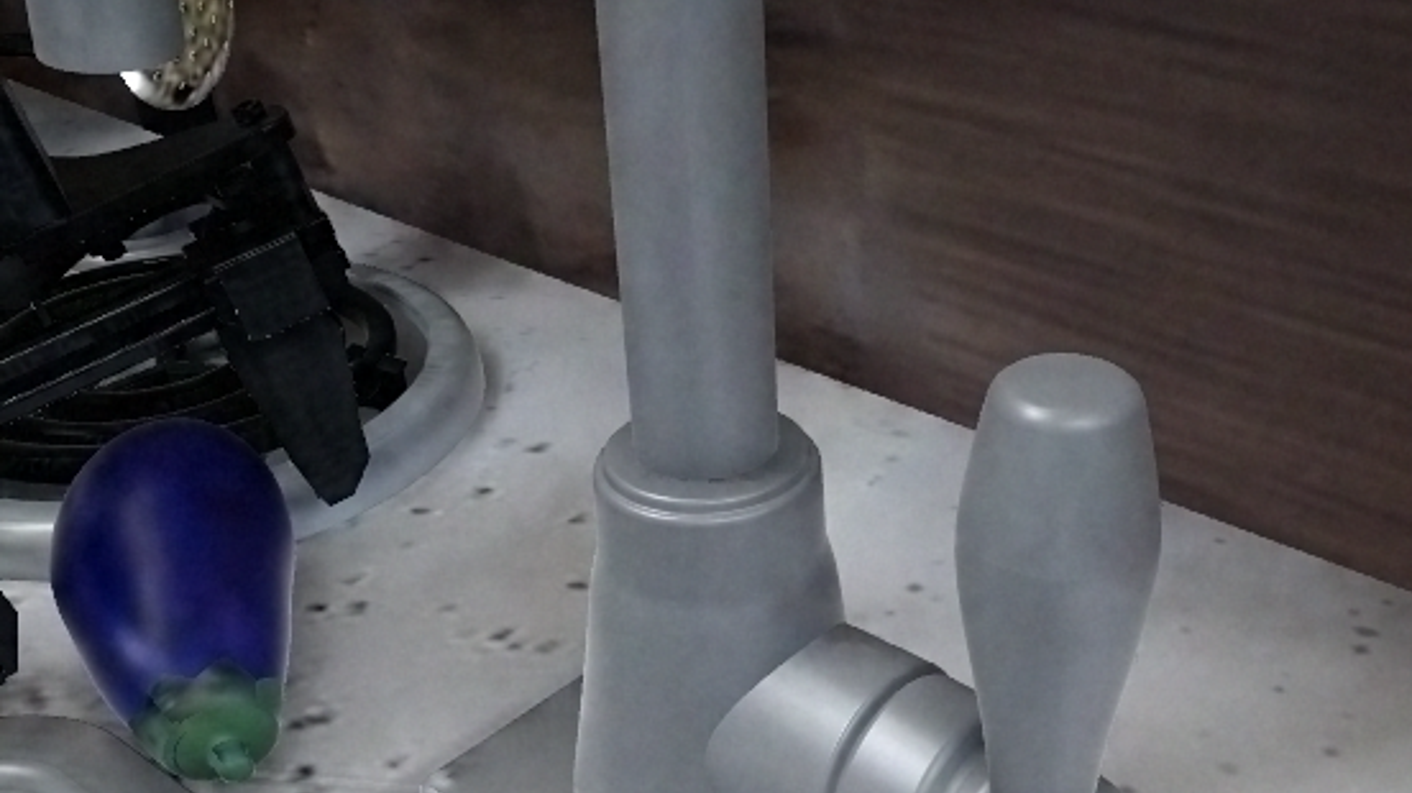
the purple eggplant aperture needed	3.8 centimetres
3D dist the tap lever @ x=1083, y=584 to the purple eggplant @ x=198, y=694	15.2 centimetres
